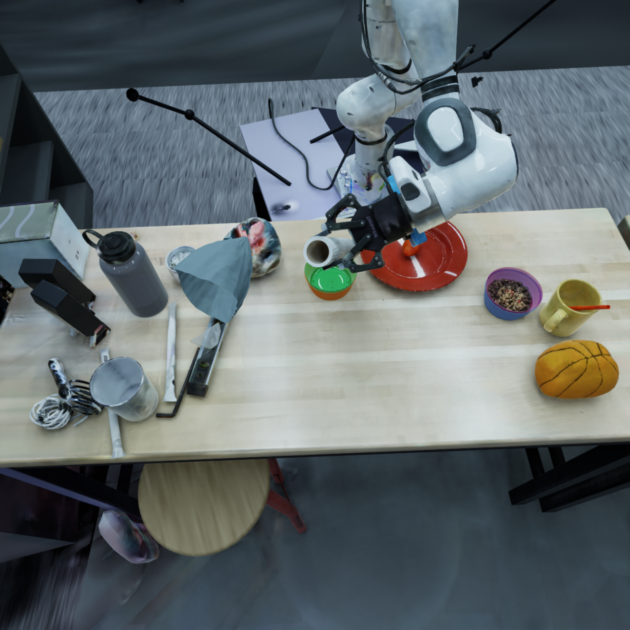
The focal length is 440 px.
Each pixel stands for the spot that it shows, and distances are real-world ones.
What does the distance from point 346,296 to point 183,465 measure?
610 millimetres

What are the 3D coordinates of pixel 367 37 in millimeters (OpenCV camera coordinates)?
(97, -514, 811)

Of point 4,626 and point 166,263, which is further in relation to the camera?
point 4,626

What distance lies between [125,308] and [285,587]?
1.17 meters

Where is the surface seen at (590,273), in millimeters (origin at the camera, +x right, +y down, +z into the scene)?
(656, -99, 1043)

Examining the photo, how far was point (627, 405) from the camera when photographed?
2.864 ft

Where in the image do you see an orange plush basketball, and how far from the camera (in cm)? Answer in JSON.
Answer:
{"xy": [558, 376], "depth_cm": 81.7}

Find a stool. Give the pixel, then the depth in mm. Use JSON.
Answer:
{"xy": [196, 507], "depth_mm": 1084}

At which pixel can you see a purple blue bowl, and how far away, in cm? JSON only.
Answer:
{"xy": [516, 272], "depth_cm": 99.2}

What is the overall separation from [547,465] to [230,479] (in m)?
1.30

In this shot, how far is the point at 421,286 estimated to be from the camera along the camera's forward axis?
1.01 metres

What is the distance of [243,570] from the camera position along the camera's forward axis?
1.59 metres

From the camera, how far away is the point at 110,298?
40.75 inches

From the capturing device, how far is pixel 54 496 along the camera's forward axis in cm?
157.5

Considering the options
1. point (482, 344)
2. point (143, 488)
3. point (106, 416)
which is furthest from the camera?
point (143, 488)

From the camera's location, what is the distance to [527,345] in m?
0.95

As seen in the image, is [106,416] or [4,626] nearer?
[106,416]

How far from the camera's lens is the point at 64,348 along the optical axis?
967 millimetres

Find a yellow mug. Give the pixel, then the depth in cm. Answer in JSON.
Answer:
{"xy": [563, 297], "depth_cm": 96.1}

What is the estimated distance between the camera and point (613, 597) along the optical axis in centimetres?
150.3

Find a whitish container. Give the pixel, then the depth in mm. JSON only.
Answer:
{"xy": [128, 382], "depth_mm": 894}

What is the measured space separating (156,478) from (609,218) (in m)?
1.34
